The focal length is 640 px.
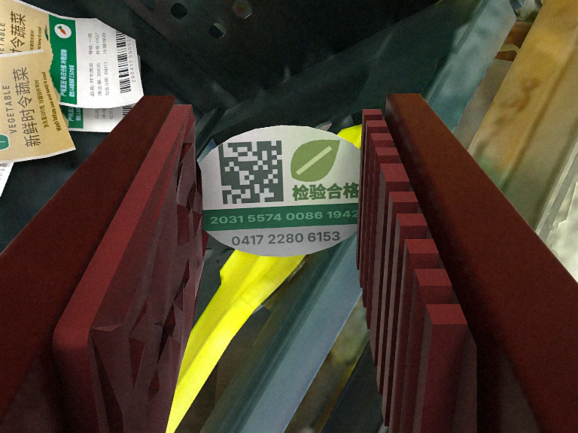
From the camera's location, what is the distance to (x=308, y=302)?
0.562 ft

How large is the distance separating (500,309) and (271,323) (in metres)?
0.17

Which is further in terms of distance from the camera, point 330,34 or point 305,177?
point 330,34

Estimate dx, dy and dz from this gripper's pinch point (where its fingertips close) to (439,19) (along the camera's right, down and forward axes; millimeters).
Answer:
(54, -66, 149)

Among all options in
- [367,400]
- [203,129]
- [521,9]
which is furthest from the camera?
[521,9]

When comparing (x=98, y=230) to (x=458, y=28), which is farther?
(x=458, y=28)

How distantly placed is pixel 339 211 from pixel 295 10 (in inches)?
9.26

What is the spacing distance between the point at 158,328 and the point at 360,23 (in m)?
0.25

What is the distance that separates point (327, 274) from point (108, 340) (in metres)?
0.14

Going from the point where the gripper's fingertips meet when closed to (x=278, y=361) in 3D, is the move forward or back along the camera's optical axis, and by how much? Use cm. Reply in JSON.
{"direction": "forward", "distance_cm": 8.7}

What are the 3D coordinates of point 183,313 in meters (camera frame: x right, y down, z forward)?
(-0.010, 0.010, 0.064)

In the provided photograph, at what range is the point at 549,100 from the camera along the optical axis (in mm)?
349

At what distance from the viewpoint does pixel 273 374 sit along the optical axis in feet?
0.54

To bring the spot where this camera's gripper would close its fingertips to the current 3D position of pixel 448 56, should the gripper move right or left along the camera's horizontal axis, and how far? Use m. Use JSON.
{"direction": "right", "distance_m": 0.050}

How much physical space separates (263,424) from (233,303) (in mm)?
60

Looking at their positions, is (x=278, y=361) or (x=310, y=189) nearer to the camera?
(x=310, y=189)

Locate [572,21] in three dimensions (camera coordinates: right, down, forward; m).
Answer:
(0.169, -0.116, 0.384)

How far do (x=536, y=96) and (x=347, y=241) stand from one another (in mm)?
241

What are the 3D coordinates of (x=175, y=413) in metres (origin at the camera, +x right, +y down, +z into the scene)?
(-0.036, 0.063, 0.207)

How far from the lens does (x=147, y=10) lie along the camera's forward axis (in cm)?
37.3

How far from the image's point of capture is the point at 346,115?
0.27 m

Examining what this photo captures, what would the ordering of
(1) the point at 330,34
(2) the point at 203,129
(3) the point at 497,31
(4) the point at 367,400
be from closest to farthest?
(3) the point at 497,31 → (1) the point at 330,34 → (4) the point at 367,400 → (2) the point at 203,129

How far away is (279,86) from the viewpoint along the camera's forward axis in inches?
13.97

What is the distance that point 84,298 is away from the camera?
0.126 ft

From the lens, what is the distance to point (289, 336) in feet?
0.55

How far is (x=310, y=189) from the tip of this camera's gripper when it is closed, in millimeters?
3

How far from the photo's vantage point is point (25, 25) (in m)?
0.40
